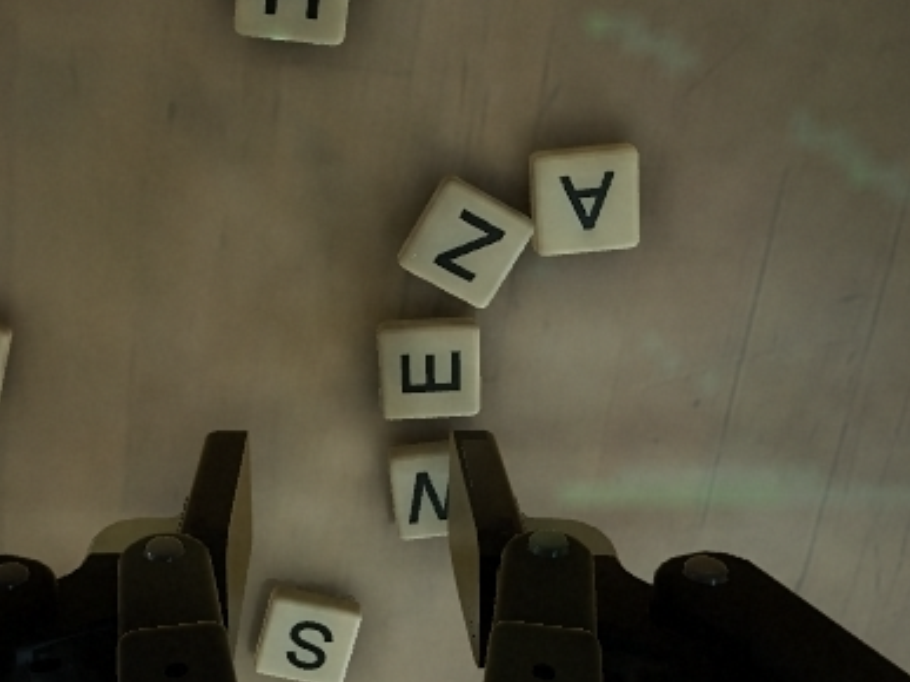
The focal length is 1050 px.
the letter tile at pixel (593, 198) real width (metres):
0.02
the letter tile at pixel (593, 198) range from camera (metres):
0.19
